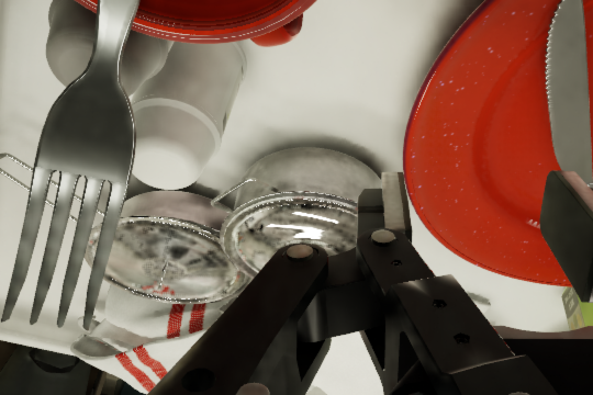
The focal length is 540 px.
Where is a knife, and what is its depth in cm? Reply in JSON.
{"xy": [567, 121], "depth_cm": 25.1}
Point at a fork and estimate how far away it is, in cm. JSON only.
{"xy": [98, 150], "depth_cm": 15.1}
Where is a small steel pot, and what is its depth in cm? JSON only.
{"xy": [327, 183], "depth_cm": 27.7}
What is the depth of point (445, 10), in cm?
23.2
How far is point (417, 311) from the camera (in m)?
0.092
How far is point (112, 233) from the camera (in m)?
0.153
